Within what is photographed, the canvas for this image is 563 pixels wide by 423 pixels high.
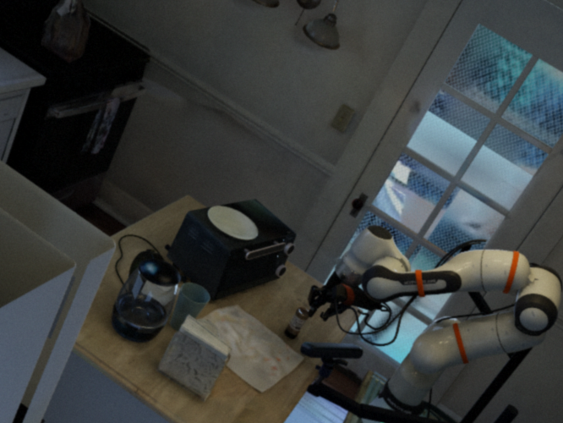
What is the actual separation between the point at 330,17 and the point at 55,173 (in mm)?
1478

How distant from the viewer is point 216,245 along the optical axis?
2386mm

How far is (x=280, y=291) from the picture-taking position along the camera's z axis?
8.824ft

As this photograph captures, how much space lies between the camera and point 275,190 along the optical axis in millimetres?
3932

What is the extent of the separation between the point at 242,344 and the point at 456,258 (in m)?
0.722

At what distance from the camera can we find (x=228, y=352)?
2.009 meters

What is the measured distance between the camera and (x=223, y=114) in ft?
12.861

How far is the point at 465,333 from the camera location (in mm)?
2072

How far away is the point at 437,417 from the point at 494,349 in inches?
20.57

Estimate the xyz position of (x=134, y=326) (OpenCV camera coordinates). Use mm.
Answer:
(-398, 311, 2107)

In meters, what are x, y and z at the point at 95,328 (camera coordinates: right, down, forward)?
(-0.506, 0.319, 2.122)

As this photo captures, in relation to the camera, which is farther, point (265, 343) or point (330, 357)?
point (265, 343)

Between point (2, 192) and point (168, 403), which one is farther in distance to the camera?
point (168, 403)

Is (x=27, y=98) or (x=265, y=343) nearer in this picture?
(x=265, y=343)

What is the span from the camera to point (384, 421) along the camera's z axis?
6.015ft

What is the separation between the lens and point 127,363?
81.27 inches

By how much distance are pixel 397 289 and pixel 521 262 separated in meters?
0.318
